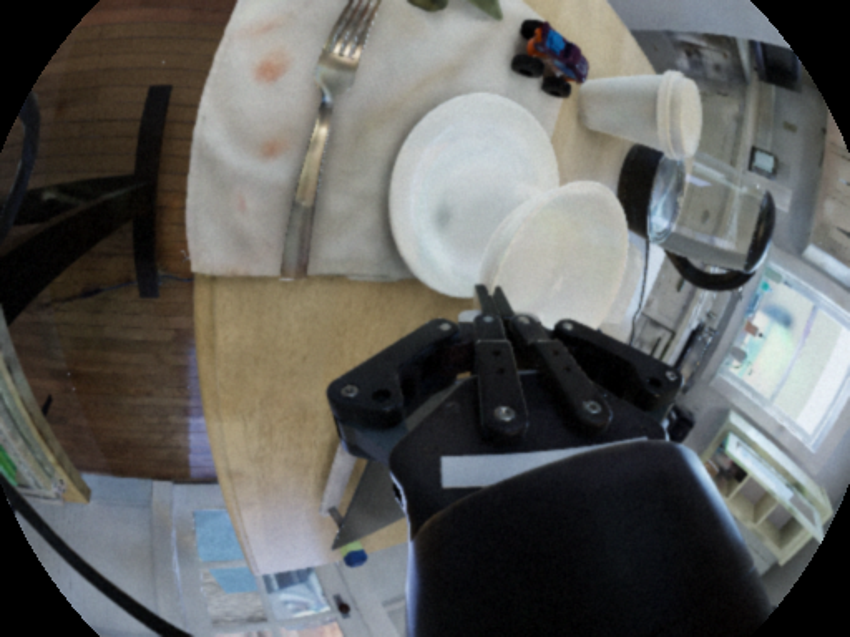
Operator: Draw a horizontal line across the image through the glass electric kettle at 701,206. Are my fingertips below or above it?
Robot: below
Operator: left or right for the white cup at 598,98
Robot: right
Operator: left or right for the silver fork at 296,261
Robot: left
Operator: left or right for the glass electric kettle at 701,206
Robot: right
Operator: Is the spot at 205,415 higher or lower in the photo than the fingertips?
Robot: lower
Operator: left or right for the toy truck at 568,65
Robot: right
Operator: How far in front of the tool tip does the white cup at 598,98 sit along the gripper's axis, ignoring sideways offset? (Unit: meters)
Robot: roughly 0.145 meters
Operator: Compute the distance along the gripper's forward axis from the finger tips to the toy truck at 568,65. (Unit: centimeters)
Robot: roughly 9.6 centimeters
